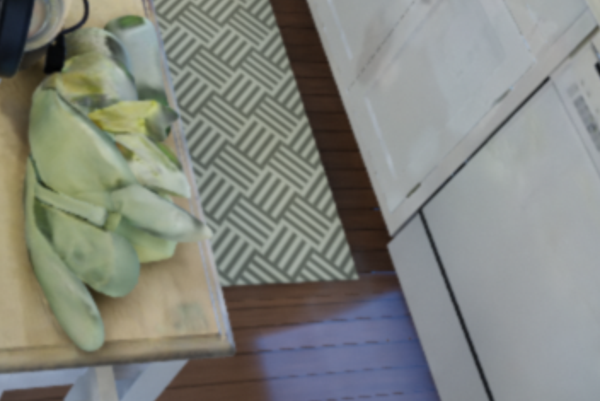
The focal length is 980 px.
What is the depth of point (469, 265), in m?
2.030
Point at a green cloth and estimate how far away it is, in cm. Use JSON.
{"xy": [96, 113], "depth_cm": 112.2}
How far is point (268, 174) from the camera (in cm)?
238.8
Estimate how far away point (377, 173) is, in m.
2.364
